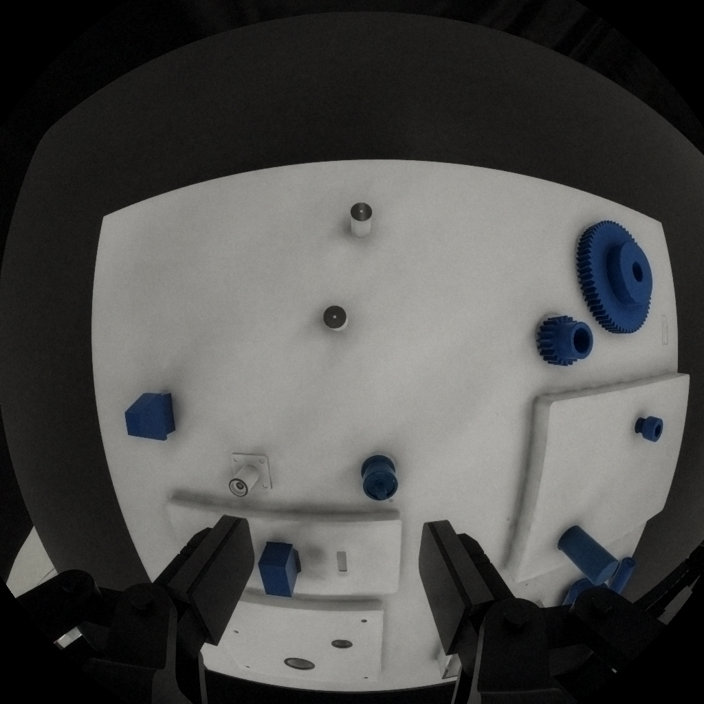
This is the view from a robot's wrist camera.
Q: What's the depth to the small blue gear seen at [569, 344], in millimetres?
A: 92 millimetres
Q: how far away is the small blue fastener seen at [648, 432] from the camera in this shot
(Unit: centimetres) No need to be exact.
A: 9 centimetres
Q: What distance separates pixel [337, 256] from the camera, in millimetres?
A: 113 millimetres
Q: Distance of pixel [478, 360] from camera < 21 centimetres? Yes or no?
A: yes
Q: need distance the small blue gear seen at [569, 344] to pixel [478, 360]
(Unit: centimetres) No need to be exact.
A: 4 centimetres
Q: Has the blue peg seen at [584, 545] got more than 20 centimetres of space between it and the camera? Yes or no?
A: no
